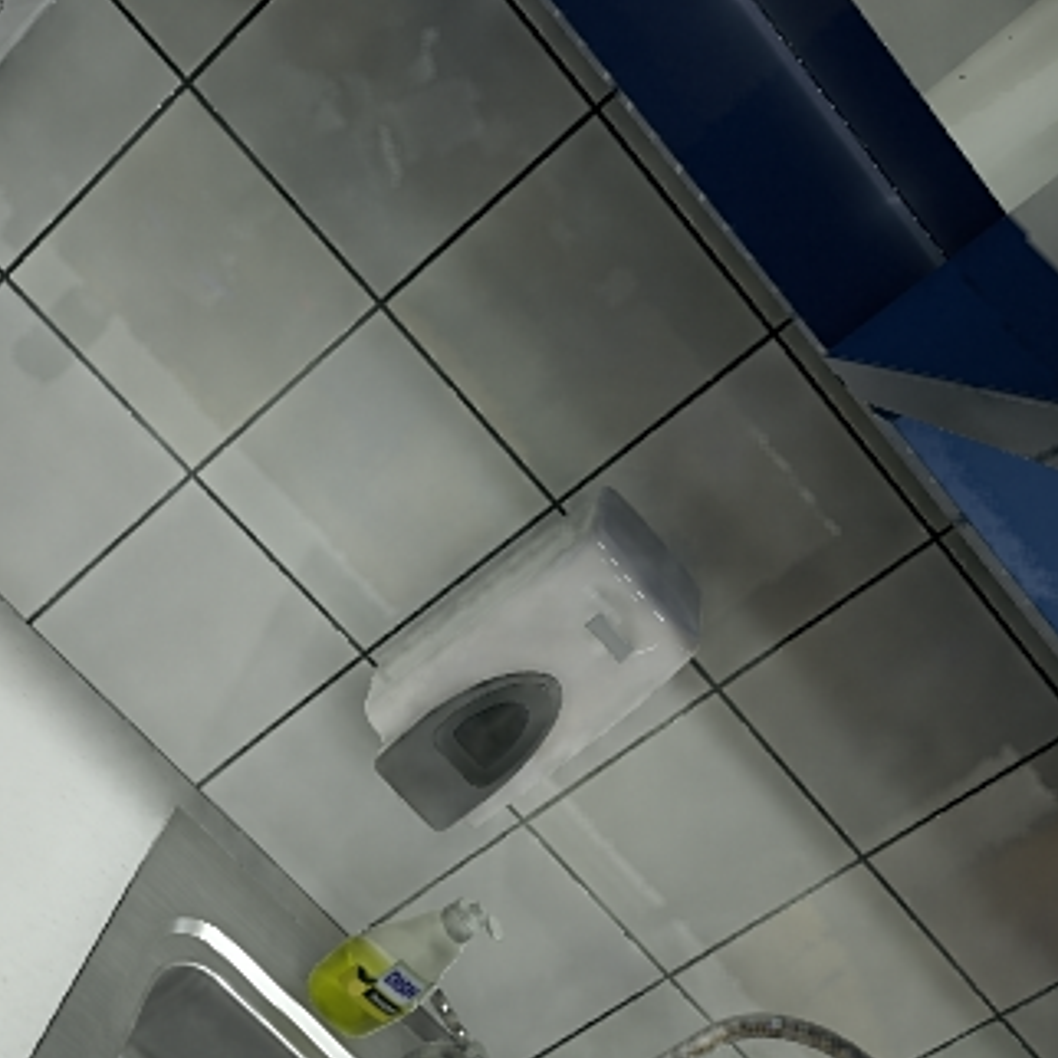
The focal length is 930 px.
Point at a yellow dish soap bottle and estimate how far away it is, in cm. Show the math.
Location: (369, 961)
Endpoints: (322, 1018), (475, 903)
Size in the image = sqrt((475 - 322)^2 + (1018 - 903)^2) = 191 px
Actual size ≈ 15.6 cm
Depth = focal length * actual size / size in the image = 930 * 15.6 / 191 = 76.0 cm
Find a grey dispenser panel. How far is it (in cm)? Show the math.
Location: (461, 734)
Endpoints: (404, 799), (551, 673)
Size in the image = sqrt((551 - 404)^2 + (799 - 673)^2) = 194 px
Actual size ≈ 14.2 cm
Depth = focal length * actual size / size in the image = 930 * 14.2 / 194 = 68.1 cm
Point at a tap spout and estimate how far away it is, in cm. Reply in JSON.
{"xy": [819, 1036], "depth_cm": 70.9}
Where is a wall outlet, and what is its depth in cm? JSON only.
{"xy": [1, 14], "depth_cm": 64.7}
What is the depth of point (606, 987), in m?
0.838
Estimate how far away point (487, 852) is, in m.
0.810
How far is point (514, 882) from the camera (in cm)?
81.6
